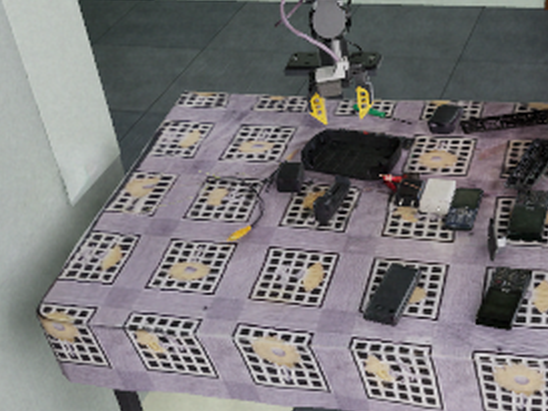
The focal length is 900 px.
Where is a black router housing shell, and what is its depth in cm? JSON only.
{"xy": [372, 153], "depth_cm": 173.8}
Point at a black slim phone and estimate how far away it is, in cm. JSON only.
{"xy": [396, 299], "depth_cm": 138.9}
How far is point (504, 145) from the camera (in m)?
1.712
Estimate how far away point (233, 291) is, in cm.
147.0
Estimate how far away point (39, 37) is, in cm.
171.1
